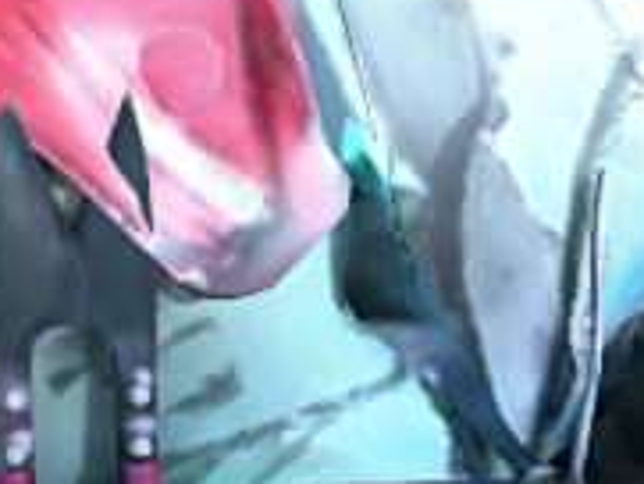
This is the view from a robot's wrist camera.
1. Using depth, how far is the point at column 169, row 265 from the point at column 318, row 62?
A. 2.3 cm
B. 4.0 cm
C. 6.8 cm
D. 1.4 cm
B
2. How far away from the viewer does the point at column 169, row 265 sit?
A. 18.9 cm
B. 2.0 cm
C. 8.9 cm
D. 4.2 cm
A
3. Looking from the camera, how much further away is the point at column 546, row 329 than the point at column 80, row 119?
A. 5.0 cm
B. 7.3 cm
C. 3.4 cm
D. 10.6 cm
C
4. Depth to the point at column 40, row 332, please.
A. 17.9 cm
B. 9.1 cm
A
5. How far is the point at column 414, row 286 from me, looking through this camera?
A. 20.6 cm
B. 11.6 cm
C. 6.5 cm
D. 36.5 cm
A
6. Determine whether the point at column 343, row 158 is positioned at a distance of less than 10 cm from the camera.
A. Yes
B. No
B
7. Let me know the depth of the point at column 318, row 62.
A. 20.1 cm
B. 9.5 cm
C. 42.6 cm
A
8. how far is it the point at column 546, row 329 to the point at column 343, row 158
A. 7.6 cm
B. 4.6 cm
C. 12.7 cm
B
